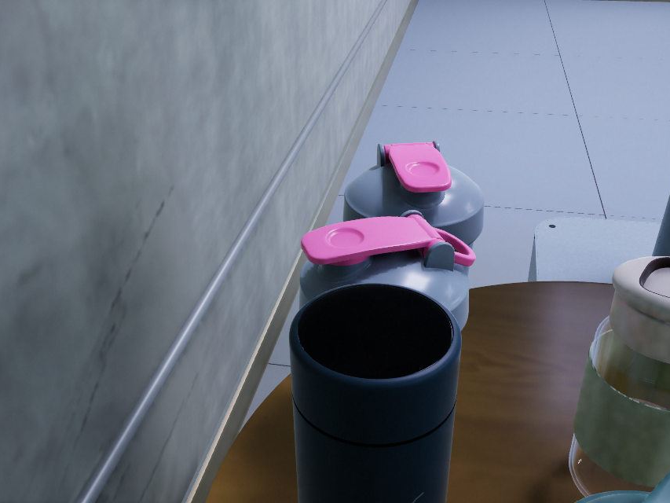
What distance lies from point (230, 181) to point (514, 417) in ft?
2.566

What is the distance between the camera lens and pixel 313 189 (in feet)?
6.228

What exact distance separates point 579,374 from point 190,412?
0.701 m

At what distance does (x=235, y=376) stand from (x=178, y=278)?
37.5 centimetres

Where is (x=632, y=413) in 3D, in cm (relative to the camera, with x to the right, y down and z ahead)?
(16.9, 9.2, 41.6)

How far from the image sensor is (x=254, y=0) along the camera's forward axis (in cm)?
126.7

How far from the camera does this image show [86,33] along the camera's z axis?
730mm

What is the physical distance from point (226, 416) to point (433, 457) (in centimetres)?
105.4

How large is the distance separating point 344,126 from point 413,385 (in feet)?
6.846

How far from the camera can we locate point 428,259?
377 millimetres

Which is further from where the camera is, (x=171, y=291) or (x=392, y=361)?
(x=171, y=291)

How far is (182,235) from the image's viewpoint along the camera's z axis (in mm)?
1031

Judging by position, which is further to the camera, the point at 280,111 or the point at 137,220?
the point at 280,111

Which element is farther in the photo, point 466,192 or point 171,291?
point 171,291

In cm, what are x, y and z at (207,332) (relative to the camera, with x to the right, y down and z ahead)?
(-20.6, 13.1, 117.5)

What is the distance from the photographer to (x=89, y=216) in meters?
0.768

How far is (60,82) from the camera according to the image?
69.0cm

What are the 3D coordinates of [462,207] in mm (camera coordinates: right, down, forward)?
(79, -28, 456)

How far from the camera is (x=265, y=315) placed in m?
1.526

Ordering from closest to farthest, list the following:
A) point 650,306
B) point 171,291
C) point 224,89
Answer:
point 650,306 → point 171,291 → point 224,89

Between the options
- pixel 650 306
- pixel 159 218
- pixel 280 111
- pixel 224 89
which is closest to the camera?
pixel 650 306

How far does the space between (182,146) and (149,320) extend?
9.58 inches

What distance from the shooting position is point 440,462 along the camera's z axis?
0.929ft
